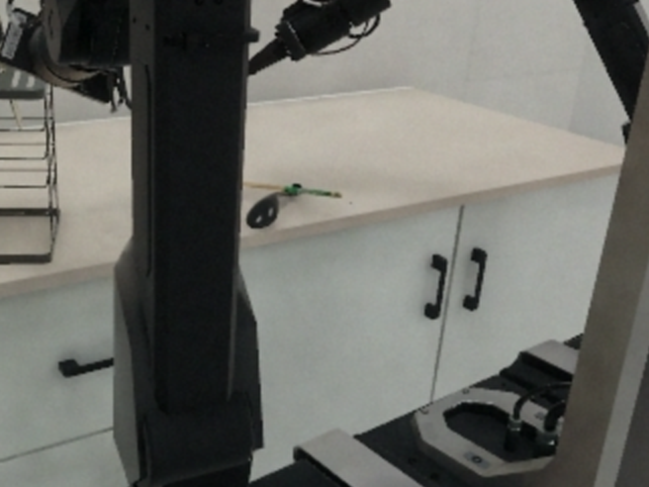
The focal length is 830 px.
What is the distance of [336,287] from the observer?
118.7cm

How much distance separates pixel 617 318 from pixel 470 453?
8.28 inches

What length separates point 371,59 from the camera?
183.2 centimetres

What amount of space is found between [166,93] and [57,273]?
0.55 m

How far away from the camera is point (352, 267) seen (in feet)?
3.91

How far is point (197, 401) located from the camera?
1.591 ft

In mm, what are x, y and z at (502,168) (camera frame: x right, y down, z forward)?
(278, -119, 1381)

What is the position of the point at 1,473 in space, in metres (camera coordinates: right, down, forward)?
(-0.387, 0.278, 0.954)

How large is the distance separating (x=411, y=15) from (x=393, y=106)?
245mm

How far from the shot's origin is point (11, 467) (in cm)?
95.9

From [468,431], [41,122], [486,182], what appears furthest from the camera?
[41,122]

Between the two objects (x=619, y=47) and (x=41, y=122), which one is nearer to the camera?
(x=619, y=47)

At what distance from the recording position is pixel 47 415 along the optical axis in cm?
96.8

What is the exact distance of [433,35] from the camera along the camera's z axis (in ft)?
6.29

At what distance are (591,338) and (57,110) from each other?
1094mm

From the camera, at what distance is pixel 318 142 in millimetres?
1453

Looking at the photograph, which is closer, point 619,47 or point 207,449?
point 207,449

